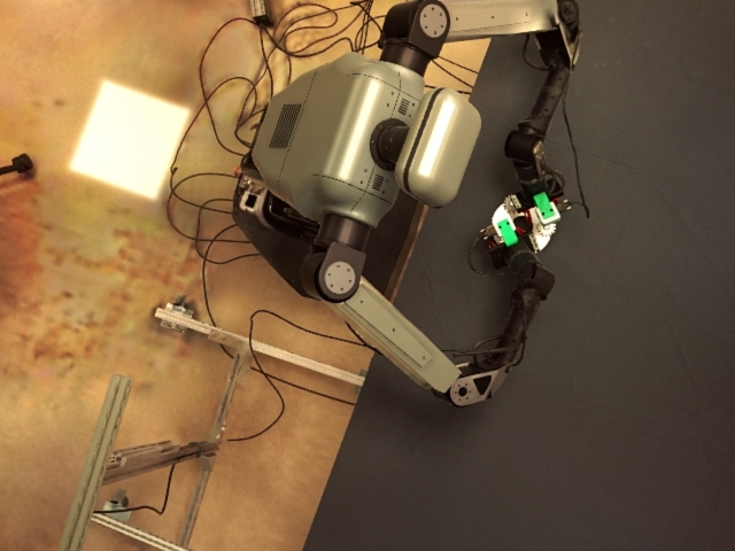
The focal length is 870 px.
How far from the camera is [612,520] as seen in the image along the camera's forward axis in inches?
75.50

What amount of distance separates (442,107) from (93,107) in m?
2.122

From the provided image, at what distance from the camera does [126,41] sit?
10.374 feet

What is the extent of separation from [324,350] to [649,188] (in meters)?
1.332

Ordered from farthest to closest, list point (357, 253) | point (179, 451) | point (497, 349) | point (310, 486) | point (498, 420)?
point (310, 486), point (179, 451), point (498, 420), point (497, 349), point (357, 253)

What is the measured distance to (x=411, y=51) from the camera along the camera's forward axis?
158.5 cm

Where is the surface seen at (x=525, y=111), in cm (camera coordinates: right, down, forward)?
(37.1, -38.4, 203.4)

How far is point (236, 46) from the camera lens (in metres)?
3.103

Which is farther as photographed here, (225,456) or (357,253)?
(225,456)

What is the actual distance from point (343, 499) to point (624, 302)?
2.572 ft

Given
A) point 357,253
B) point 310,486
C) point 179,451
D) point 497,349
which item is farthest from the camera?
point 310,486

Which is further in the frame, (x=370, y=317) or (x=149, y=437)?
(x=149, y=437)

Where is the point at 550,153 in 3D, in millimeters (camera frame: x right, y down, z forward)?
(426, -285, 2017)

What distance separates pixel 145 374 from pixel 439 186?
1.920 meters

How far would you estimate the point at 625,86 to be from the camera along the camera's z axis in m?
2.009

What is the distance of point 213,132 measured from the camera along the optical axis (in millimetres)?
3082

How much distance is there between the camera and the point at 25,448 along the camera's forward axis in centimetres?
306.0

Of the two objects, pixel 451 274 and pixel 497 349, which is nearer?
pixel 497 349

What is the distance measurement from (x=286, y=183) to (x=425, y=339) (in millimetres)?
397

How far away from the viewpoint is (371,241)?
8.674 ft

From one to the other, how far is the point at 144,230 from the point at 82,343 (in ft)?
1.503

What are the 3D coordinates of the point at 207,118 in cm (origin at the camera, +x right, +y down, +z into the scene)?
(-57.1, -55.9, 309.0)

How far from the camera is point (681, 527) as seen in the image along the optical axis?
189.7 centimetres
